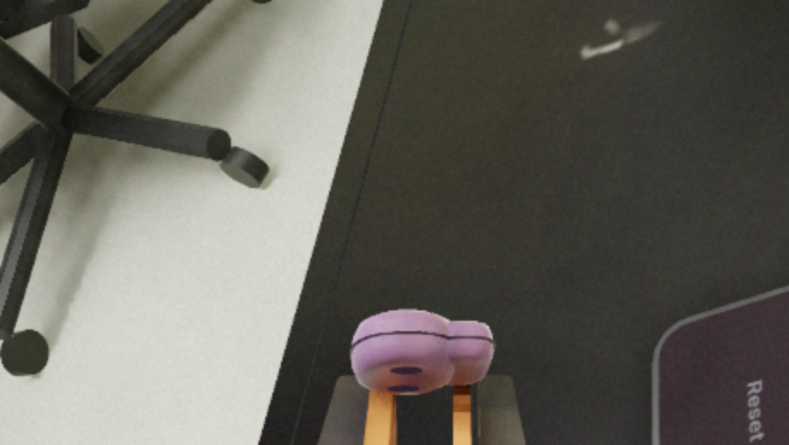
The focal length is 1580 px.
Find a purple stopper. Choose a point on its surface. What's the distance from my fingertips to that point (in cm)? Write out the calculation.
Where the fingertips would meet: at (425, 434), depth ≈ 19.3 cm
Purple stopper: at (378, 359), depth ≈ 17.3 cm
Forward = object depth − fingertip depth = 17.3 − 19.3 = -2.0 cm
Right of the fingertips ≈ -0.5 cm
Down from the fingertips ≈ -1.2 cm
Total distance = √(forward² + right² + down²) = √((-2.0)² + (-0.5)² + (-1.2)²) = 2.4 cm
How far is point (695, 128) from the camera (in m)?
0.41
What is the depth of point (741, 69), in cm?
40.9
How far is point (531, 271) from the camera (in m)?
0.41
